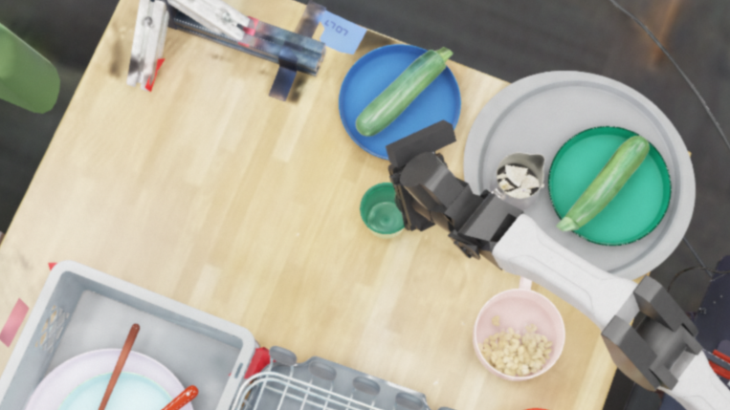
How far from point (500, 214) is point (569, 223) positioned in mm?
293

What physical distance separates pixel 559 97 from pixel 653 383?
0.58 meters

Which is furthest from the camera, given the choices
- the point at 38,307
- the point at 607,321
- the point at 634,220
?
the point at 634,220

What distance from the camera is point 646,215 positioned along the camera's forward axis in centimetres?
189.6

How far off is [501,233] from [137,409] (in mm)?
606

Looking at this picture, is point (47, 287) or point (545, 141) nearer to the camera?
point (47, 287)

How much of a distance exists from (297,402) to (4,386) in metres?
0.39

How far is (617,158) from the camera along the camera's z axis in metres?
1.88

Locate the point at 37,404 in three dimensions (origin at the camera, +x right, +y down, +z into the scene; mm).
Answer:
(-460, 282, 1837)

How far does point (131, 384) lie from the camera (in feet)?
6.04

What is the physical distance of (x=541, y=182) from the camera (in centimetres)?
183.4

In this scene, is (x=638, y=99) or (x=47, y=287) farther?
(x=638, y=99)

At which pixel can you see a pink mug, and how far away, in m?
[535,310], 1.858 m

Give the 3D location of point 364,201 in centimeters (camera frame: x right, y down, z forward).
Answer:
(-0.1, -0.6, 184.4)

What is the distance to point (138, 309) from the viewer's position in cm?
186.8

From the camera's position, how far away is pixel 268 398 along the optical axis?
1.82 meters

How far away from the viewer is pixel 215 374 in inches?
72.81

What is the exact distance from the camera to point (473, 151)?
6.280 ft
